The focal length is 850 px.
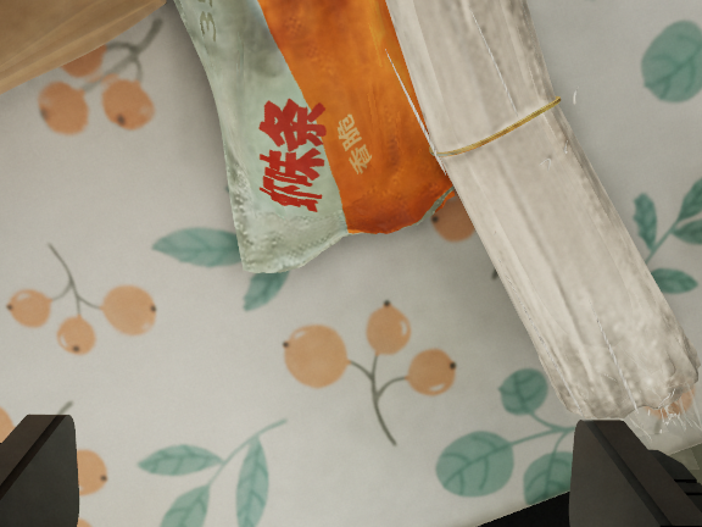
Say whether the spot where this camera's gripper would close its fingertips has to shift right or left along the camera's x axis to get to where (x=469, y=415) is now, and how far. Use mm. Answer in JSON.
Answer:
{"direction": "right", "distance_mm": 56}

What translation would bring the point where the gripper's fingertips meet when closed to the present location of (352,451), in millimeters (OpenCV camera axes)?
(6, 47, 215)

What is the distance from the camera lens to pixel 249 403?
35.6 cm

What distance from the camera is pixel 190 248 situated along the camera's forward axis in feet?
1.10

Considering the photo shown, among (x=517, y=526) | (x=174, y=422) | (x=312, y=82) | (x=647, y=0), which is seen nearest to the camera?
(x=312, y=82)

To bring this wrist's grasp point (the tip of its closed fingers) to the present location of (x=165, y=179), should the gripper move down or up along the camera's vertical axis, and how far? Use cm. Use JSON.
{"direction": "up", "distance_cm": 6.6}

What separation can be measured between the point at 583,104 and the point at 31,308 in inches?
9.17

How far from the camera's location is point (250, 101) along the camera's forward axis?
0.30 meters

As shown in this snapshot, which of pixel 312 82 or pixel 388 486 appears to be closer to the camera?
pixel 312 82

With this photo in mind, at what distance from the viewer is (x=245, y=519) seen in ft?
1.22

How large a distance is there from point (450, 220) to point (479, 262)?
2.2 centimetres

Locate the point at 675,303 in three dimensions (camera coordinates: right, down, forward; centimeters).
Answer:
(13.8, 1.7, 36.7)

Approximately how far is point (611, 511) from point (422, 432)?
0.24 metres

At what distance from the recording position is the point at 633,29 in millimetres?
333

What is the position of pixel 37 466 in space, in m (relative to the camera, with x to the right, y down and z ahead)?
(-0.047, 0.030, 0.125)

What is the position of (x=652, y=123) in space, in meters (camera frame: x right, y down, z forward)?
(0.120, -0.056, 0.344)

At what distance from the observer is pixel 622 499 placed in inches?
4.81

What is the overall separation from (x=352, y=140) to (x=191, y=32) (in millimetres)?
71

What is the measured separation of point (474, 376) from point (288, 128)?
0.454 feet

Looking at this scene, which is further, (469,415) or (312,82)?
(469,415)

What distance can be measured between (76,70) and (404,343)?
0.17 m

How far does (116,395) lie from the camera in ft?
1.14

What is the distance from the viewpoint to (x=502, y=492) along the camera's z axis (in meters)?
0.38

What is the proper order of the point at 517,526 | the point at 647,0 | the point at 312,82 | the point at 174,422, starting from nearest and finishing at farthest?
1. the point at 312,82
2. the point at 647,0
3. the point at 174,422
4. the point at 517,526

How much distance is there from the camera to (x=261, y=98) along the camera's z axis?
296 mm

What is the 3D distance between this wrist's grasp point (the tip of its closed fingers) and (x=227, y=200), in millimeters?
194

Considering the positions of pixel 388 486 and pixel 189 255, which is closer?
pixel 189 255
